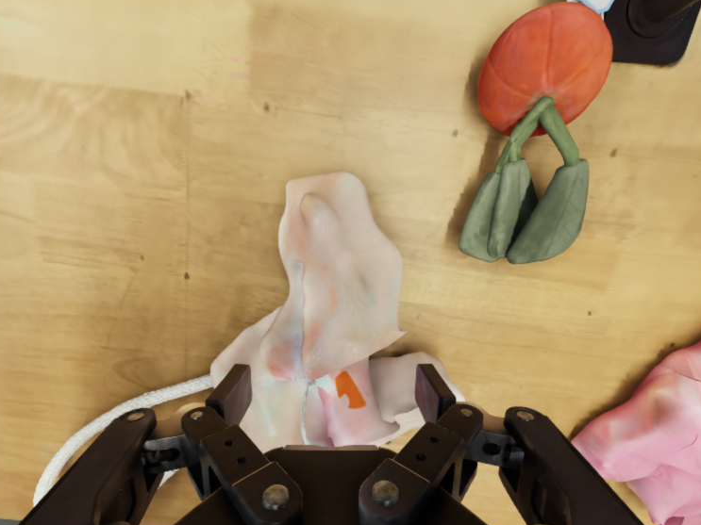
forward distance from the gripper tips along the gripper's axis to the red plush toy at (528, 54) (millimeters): 71
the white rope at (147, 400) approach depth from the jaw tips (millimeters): 110
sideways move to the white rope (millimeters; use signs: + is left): +181
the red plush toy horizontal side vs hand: right
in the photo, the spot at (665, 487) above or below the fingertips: below
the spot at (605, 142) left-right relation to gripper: right
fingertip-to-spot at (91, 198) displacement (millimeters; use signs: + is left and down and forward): (+213, -99, +125)
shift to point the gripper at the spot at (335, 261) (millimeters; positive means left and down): (-1, -51)
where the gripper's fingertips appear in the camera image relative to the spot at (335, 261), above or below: below
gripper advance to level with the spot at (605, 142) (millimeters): 129
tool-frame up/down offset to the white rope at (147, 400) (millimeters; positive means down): +89
